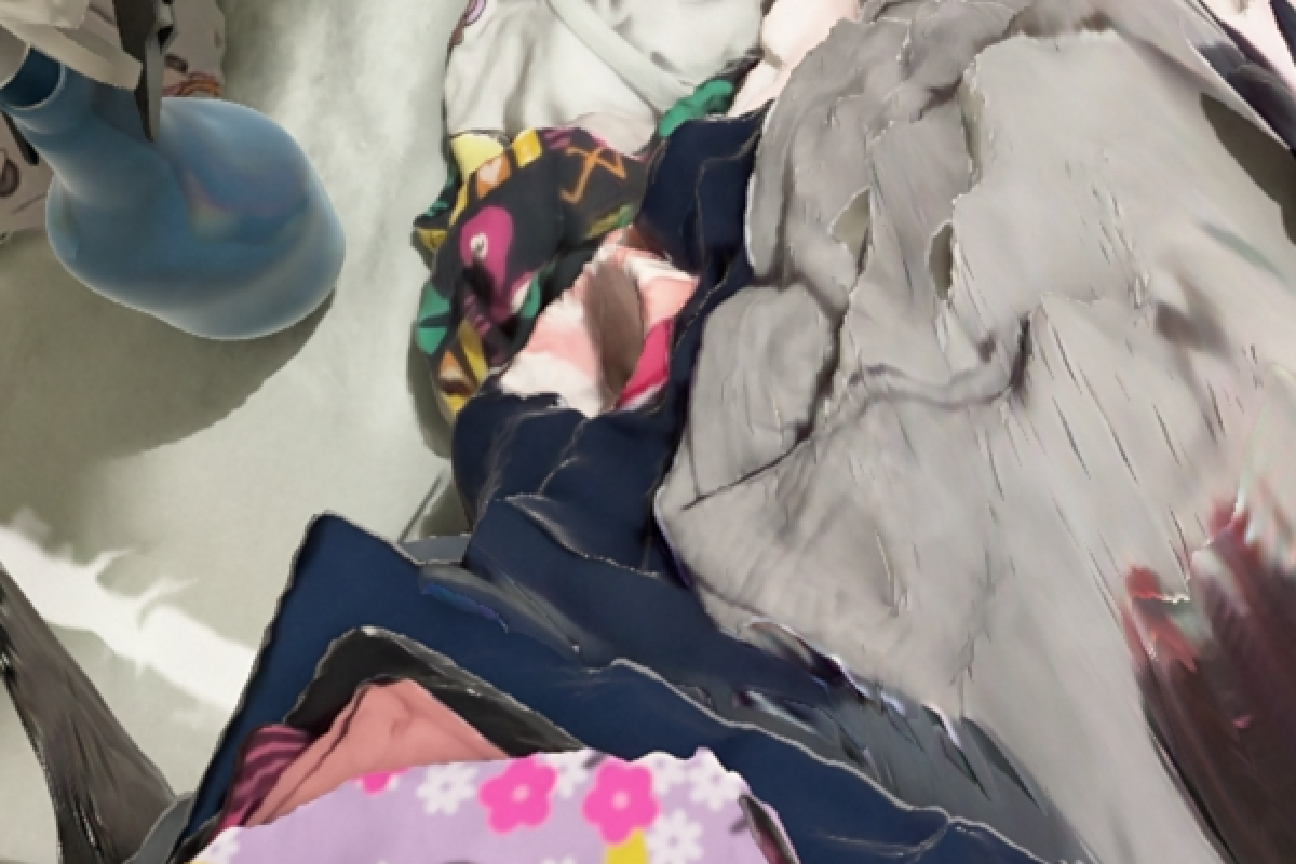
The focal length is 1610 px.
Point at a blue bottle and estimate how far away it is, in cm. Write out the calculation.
Pixel: (135, 221)
Edge pixels: (129, 306), (188, 97)
Size in pixels = sqrt((188 - 129)^2 + (306 - 97)^2) = 217 px
True size ≈ 7.9 cm
Distance = focal length * true size / size in pixels = 1610 * 7.9 / 217 = 58.6 cm
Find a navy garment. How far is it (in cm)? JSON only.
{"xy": [541, 519], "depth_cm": 47.6}
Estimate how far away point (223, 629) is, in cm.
66.3
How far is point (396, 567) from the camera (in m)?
0.471
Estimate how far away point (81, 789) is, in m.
0.488
